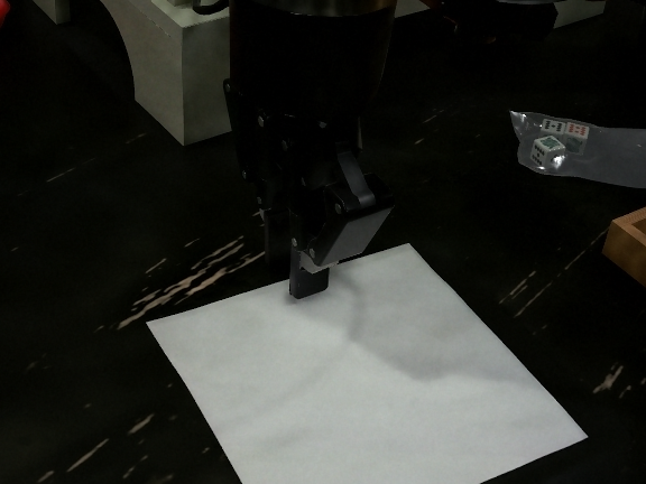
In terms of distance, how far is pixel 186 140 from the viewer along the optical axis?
2.229ft

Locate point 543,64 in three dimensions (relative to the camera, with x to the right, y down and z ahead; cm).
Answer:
(17.4, -14.0, 80.7)

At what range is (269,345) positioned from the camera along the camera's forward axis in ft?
1.762

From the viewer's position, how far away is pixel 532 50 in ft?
2.702

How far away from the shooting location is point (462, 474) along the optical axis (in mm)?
480

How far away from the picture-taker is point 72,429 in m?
0.487

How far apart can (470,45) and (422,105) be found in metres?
0.110

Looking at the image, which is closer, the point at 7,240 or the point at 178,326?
the point at 178,326

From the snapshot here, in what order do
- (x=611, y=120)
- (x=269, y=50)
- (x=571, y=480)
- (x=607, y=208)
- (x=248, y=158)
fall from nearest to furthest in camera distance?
(x=269, y=50)
(x=571, y=480)
(x=248, y=158)
(x=607, y=208)
(x=611, y=120)

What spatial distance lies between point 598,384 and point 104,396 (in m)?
0.254

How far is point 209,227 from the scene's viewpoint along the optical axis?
614 mm

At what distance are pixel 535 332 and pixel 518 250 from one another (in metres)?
0.071

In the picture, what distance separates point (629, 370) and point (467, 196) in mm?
166

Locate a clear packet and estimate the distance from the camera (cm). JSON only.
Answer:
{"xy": [618, 163], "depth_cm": 67.8}

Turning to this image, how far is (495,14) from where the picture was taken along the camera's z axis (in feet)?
1.497

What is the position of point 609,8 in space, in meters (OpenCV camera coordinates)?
(0.252, -0.206, 0.898)

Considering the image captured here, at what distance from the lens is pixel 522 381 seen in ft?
1.739

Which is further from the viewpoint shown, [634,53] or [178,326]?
[634,53]
